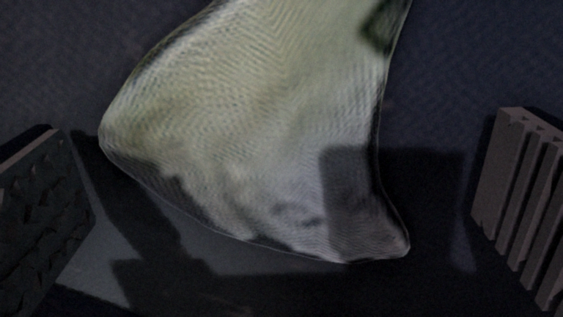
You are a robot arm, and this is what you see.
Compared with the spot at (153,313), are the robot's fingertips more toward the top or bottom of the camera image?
top
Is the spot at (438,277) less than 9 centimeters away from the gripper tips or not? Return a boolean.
true
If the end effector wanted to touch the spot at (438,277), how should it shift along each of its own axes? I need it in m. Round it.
0.04 meters to the right, 0.04 meters down, 0.01 meters forward
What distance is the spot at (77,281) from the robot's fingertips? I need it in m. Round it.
0.07 meters
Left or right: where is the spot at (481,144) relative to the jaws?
right
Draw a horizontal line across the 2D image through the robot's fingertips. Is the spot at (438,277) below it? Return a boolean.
true
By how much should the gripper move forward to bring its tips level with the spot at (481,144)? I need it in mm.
7 millimeters
